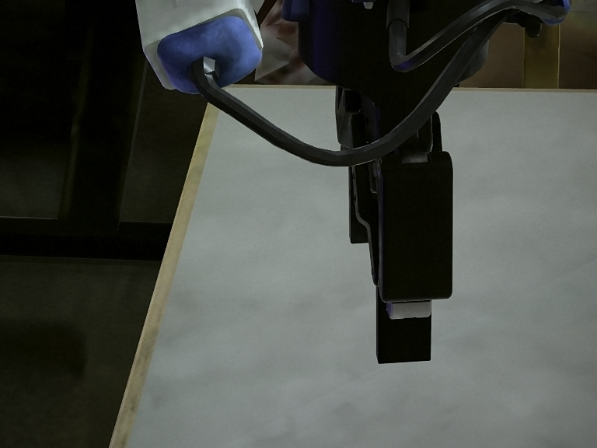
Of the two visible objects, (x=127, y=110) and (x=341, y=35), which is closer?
(x=341, y=35)

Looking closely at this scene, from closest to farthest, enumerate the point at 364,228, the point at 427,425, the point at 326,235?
the point at 364,228, the point at 427,425, the point at 326,235

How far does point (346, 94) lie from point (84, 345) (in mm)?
1758

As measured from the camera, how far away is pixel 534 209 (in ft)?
4.39

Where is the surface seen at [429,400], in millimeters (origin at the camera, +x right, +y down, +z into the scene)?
(72, 97, 1162)

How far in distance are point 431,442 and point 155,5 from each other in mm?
432

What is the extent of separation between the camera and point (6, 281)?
2.71 meters

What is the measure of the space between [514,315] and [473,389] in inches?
3.10

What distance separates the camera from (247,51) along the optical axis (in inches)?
29.20

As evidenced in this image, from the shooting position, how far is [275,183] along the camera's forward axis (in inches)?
54.14

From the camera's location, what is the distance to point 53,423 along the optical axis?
8.016 ft

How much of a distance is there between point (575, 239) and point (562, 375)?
5.82 inches

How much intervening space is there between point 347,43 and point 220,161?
1.994 ft

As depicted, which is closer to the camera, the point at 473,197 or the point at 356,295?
the point at 356,295

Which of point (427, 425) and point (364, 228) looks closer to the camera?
point (364, 228)

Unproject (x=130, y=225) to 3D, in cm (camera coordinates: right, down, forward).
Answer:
(-21.6, 0.1, 271.6)

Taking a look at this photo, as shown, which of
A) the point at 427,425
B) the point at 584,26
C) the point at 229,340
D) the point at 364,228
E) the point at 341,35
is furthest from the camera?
the point at 584,26

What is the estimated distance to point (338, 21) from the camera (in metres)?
0.80

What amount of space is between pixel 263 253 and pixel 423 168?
0.52m

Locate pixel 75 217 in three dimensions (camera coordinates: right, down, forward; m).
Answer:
(-0.285, -0.008, 2.713)

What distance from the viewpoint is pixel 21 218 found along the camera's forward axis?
274.5cm

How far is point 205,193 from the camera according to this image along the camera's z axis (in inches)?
53.84

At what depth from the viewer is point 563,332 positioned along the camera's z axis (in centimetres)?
121.6
